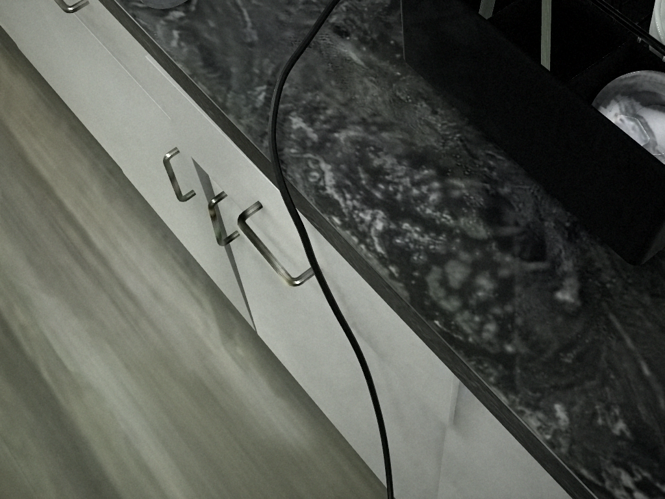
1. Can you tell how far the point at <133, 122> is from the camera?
About 121.0 cm.
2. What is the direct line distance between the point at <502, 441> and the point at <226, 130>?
About 36.2 cm.
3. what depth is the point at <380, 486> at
About 139.5 cm.
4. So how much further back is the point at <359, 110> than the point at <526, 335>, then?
About 11.6 cm.
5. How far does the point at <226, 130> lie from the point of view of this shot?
About 75.5 cm.
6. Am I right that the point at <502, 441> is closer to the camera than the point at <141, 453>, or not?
Yes.
